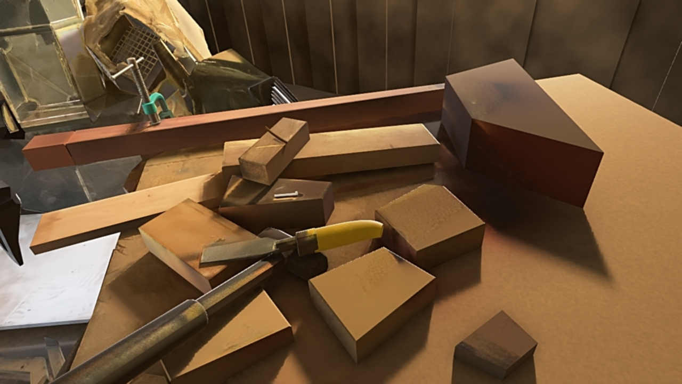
### Please work out how wide the wooden block at pixel (272,159) is. Report lengths in centimeters.
5.6 cm

### Camera-to-chisel range in centimeters?
46.5 cm

### Compare the long wooden block at pixel (403,152) with the wooden block at pixel (272,159): which one is closer to the camera?
The wooden block

